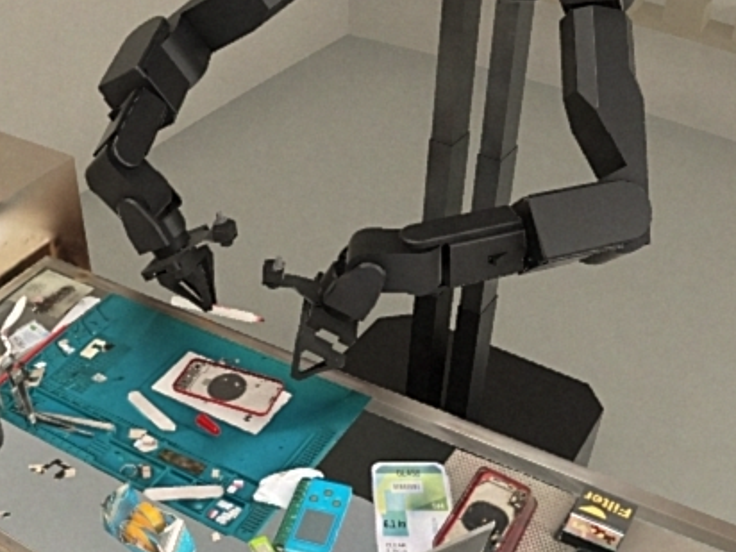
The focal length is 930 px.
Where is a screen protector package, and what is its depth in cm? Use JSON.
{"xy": [424, 508], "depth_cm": 110.5}
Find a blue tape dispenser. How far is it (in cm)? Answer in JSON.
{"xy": [134, 518], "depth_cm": 102.7}
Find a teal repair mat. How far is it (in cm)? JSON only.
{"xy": [281, 449], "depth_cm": 118.5}
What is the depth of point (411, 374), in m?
1.939
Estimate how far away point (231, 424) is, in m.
1.215
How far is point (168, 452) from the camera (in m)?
1.168
